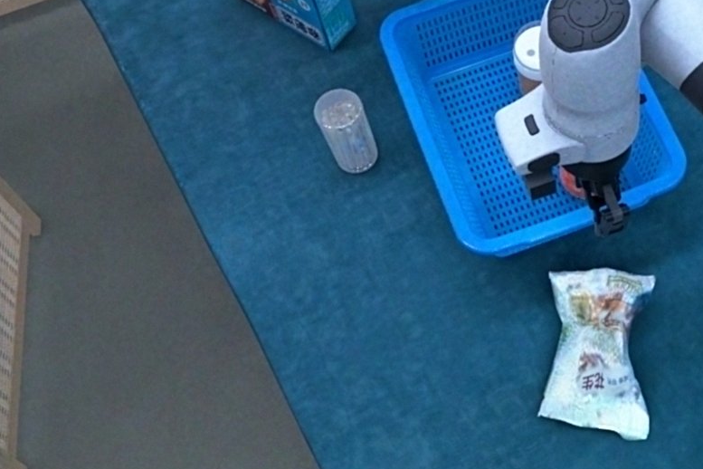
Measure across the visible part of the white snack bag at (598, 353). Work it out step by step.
Actual size ≈ 17.1 cm
Edge pixels: (592, 427), (605, 268)
Size in the image = √((605 − 592)² + (427 − 268)²) = 160 px
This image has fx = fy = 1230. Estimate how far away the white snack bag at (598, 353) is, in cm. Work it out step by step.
Distance = focal length × actual size / size in the image = 1230 × 17.1 / 160 = 131.5 cm
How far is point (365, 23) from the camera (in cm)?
162.3
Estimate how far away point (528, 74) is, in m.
1.479
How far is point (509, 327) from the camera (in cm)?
139.5
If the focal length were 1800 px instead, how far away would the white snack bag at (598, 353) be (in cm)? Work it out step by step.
Distance = focal length × actual size / size in the image = 1800 × 17.1 / 160 = 192.4 cm
